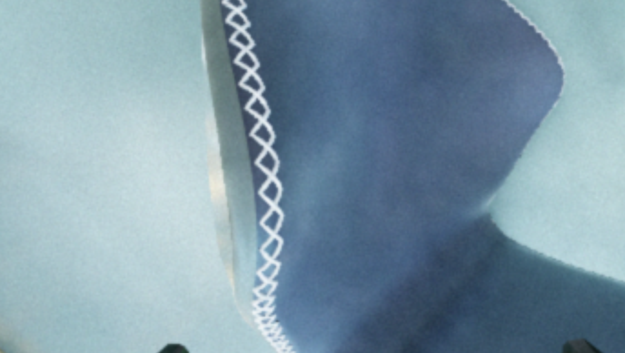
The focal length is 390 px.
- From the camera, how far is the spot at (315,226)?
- 23.6 centimeters
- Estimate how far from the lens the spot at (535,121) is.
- 45.1 centimeters
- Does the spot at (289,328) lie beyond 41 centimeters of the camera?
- no
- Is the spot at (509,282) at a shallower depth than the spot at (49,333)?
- yes
